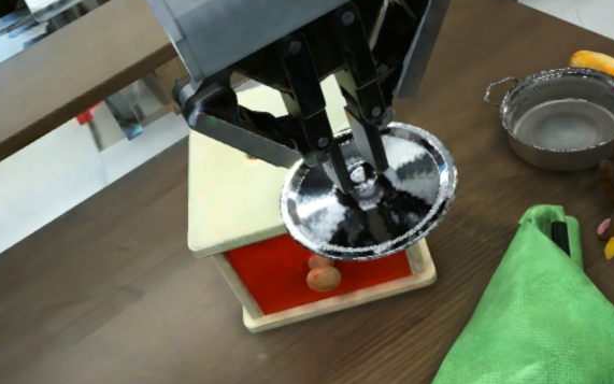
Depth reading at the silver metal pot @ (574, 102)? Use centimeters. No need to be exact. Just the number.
54
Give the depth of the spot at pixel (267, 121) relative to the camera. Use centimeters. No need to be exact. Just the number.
30
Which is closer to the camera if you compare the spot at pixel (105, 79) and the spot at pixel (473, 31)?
spot at pixel (105, 79)
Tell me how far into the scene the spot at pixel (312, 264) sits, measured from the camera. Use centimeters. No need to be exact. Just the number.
43
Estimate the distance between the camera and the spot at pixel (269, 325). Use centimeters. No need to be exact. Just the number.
47
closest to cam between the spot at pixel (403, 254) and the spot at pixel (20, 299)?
spot at pixel (403, 254)
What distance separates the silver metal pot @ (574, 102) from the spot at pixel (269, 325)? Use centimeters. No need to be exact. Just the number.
32
